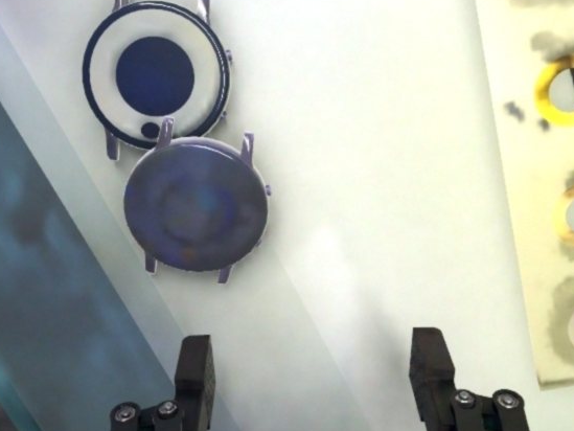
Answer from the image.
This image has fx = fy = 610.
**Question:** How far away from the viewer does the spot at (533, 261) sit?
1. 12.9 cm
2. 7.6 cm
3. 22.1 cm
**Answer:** 3

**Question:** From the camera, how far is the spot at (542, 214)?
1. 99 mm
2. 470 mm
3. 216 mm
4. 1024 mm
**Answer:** 3

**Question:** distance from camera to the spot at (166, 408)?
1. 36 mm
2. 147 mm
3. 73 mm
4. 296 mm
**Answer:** 2

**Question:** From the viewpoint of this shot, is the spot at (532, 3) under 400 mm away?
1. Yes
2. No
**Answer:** 1

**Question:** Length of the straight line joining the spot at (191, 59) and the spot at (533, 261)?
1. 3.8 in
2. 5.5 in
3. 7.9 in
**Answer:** 2

